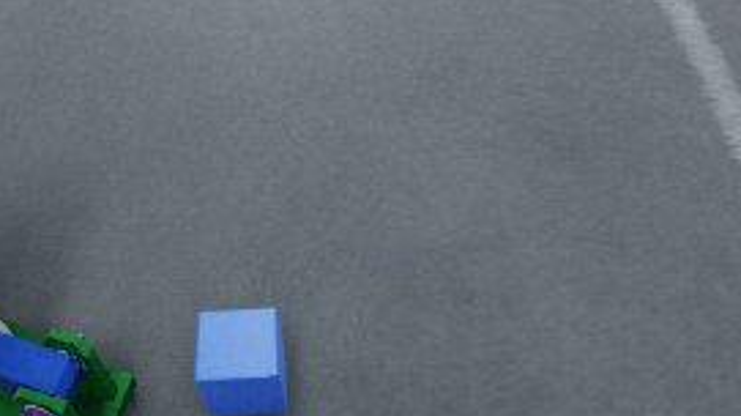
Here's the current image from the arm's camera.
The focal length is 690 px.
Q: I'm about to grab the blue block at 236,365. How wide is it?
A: Approximately 3.8 centimetres.
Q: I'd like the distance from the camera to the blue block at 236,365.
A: Approximately 27.3 centimetres.
